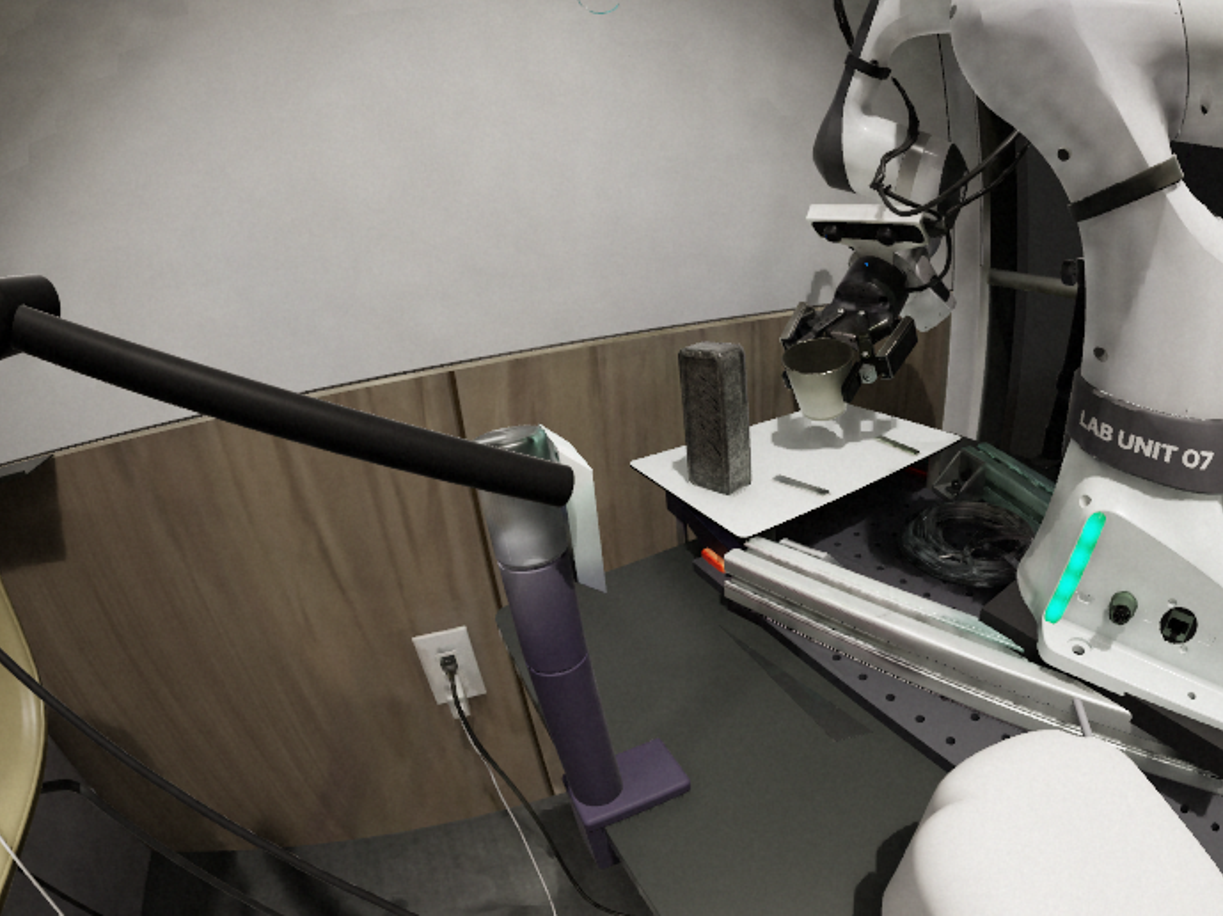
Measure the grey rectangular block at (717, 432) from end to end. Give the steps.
Actual size ≈ 13.1 cm
Endpoints: (710, 342), (723, 495)
Size in pixels = √((723 - 710)² + (495 - 342)²) = 154 px
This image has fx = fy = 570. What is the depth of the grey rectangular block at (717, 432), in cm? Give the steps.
Depth = focal length × actual size / size in pixels = 570 × 13.1 / 154 = 48.5 cm
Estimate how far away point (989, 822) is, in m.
0.13
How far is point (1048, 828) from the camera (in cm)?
11.3
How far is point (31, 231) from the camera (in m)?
0.40
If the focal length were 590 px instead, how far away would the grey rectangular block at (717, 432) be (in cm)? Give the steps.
Depth = focal length × actual size / size in pixels = 590 × 13.1 / 154 = 50.2 cm
